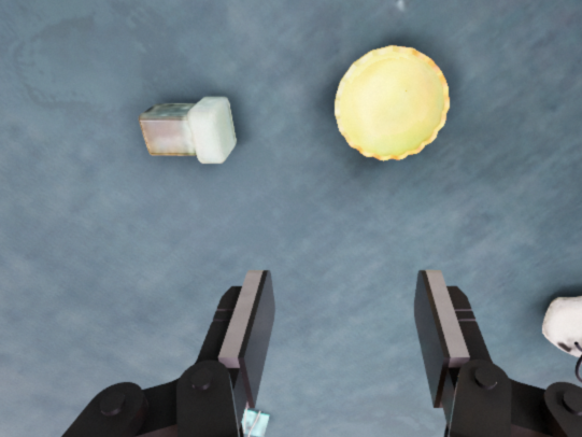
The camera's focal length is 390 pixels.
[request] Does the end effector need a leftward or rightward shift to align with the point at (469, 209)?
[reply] right
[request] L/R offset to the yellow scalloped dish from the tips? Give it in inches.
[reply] right: 1.2 in
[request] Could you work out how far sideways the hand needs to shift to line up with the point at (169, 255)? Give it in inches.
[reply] left: 4.0 in
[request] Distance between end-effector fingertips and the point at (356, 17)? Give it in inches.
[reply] approx. 4.3 in
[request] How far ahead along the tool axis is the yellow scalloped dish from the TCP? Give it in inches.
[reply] approx. 2.9 in
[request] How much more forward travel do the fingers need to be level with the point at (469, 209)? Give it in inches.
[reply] approx. 3.1 in
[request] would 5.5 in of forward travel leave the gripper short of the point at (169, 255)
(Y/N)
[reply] N
